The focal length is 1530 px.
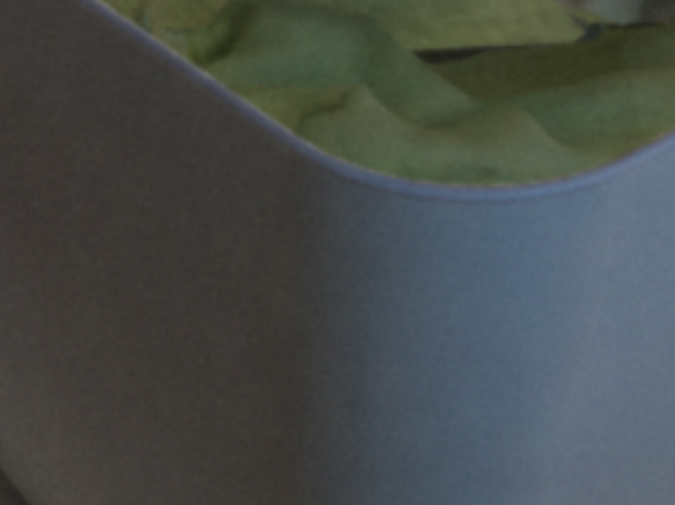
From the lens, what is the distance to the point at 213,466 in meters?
0.235

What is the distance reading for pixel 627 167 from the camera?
0.173 metres

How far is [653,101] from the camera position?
1.250 feet

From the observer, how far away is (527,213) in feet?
0.562

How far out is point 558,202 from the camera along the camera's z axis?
17.1 cm

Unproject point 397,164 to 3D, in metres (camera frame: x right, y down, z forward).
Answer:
(0.013, -0.019, 0.335)

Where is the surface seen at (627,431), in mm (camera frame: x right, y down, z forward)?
(40, 25, 218)

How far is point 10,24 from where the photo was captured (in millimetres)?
227

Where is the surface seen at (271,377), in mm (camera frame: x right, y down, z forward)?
(-9, 17, 206)

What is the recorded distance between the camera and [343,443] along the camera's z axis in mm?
203

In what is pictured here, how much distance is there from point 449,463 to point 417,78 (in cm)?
18.1

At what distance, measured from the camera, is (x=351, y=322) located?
0.615 ft

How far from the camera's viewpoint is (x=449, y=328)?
184 millimetres
